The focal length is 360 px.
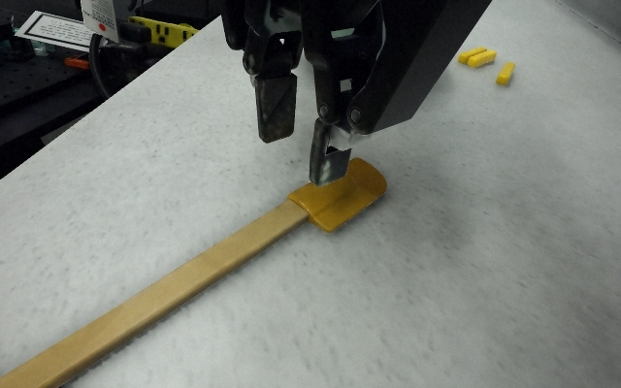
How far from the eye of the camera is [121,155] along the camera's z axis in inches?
9.47

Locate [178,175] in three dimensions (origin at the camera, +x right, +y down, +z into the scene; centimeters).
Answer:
(-8.6, -1.2, 23.1)

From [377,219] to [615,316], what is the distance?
4.99 inches

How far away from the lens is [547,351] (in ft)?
0.53

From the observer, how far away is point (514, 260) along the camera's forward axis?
20.1 centimetres

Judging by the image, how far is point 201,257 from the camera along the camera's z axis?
17.4 cm

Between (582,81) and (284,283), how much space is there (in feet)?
1.49

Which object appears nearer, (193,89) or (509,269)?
(509,269)

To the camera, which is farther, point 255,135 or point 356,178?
point 255,135

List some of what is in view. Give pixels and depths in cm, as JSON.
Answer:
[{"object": "yellow spatula", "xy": [225, 254], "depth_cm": 17.7}]

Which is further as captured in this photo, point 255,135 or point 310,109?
point 310,109

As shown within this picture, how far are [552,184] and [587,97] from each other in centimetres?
20.6

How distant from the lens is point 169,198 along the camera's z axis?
0.21 m

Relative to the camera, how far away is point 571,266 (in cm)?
20.2

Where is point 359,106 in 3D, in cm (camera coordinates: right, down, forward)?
(1.8, -3.2, 13.1)

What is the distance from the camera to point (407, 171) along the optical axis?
256 millimetres

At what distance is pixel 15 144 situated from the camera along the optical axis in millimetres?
354

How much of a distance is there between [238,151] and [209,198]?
0.05m
